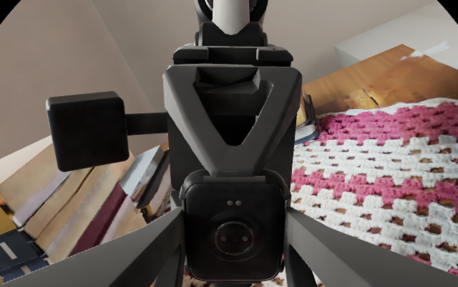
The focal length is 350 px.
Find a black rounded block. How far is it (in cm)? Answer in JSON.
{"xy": [239, 215], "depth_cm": 11.7}
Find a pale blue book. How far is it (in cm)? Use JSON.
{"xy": [136, 173], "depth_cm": 57.2}
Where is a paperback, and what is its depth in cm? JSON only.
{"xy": [21, 248], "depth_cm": 25.0}
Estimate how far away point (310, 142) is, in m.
0.493
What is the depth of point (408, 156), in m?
0.367
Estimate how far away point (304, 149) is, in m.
0.477
